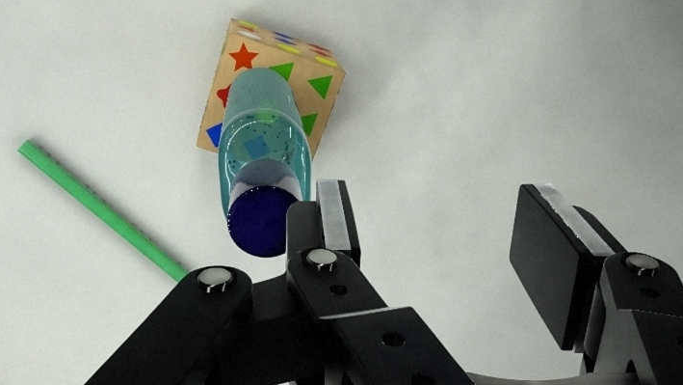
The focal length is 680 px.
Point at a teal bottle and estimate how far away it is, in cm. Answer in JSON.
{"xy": [254, 109], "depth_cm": 22.1}
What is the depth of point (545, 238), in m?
0.15
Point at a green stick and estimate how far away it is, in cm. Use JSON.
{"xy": [81, 189], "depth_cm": 36.2}
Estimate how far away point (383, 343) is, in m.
0.09
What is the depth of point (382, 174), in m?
0.38
